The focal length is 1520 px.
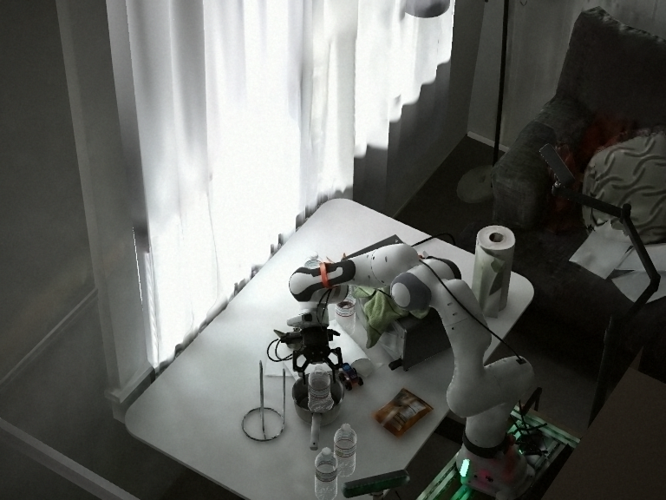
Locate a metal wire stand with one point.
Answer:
[261,384]

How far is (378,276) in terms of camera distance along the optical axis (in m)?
4.186

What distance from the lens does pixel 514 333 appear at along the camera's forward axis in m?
5.731

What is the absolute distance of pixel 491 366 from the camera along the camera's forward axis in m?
4.047

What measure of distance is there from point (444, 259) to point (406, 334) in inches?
15.45

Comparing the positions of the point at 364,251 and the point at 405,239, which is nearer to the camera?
the point at 364,251

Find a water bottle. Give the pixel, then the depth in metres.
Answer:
[341,444], 4.227 metres

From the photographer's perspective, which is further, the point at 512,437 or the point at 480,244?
the point at 480,244

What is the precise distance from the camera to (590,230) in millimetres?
5477

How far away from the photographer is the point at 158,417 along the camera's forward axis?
4.479 metres

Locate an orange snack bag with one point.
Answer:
(401, 418)

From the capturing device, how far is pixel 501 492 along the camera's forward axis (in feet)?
12.788

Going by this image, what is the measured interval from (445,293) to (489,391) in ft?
0.921

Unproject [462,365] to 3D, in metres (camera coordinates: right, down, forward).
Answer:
(0.343, 0.304, 4.019)

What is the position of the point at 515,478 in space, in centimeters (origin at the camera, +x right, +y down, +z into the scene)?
(50.3, 63.0, 419.1)

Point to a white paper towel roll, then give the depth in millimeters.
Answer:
[486,268], 4637 millimeters

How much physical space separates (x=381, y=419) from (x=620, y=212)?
3.001 feet

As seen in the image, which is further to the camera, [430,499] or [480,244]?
[480,244]

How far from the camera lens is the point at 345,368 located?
4.567 metres

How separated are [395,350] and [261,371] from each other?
49.9 centimetres

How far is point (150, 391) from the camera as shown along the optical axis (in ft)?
14.924
